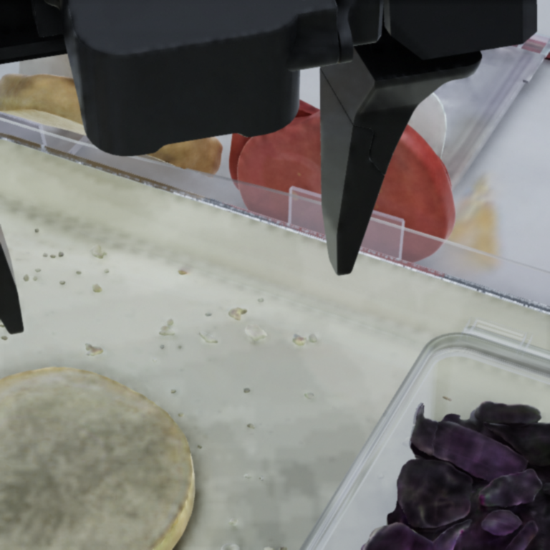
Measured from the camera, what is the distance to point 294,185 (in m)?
0.685

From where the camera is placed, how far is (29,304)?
676mm

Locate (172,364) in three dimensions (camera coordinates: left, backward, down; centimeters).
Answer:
(3.5, -65.4, 3.1)

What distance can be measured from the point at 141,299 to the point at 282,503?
10.8 cm

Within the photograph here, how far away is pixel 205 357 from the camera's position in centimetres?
65.8

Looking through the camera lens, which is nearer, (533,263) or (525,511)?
(525,511)

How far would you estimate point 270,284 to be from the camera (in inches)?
26.94

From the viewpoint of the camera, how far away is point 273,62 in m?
0.403

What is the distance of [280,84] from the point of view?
0.409 meters

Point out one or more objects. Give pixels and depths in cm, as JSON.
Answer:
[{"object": "purple cabbage shred", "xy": [475, 446], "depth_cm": 59.0}]

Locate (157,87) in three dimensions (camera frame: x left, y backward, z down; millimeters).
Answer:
(24, -401, -39)

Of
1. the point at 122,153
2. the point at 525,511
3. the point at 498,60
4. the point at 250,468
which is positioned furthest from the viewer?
the point at 498,60

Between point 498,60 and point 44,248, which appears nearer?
point 44,248

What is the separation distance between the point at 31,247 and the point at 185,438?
0.124 meters

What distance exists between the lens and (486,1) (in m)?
0.464

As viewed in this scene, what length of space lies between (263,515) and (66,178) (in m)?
0.168

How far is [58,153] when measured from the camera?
703 millimetres

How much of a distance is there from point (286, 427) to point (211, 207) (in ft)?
0.311
